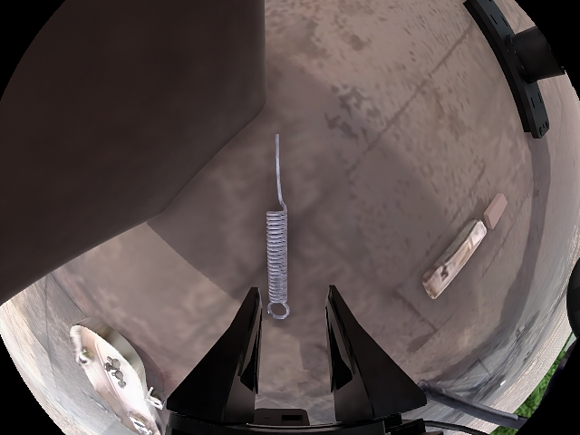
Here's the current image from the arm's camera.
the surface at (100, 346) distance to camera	15.9cm
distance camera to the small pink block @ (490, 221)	14.7cm
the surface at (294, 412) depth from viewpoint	11.6cm
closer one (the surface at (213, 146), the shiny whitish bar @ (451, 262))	The surface at (213, 146)
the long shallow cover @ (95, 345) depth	15.8cm
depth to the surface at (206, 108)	6.6cm
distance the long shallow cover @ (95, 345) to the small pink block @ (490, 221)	47.5cm
